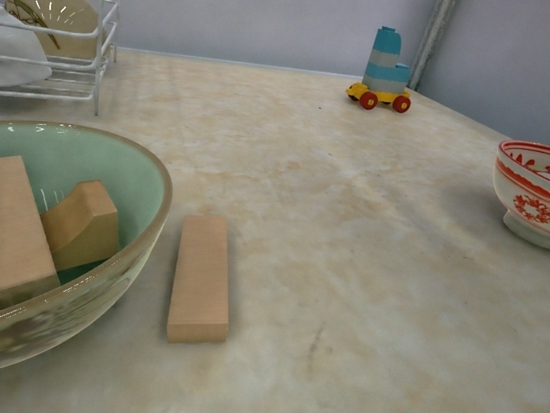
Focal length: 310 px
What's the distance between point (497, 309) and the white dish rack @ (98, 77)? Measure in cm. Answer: approx. 37.3 cm
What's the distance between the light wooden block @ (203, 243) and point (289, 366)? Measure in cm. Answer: approx. 7.7 cm
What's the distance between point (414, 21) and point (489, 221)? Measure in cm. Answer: approx. 64.7 cm
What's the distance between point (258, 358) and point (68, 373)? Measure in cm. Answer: approx. 7.5 cm
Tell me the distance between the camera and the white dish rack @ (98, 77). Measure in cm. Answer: approx. 30.1 cm
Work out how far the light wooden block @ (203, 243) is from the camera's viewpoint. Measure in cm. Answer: approx. 17.4 cm
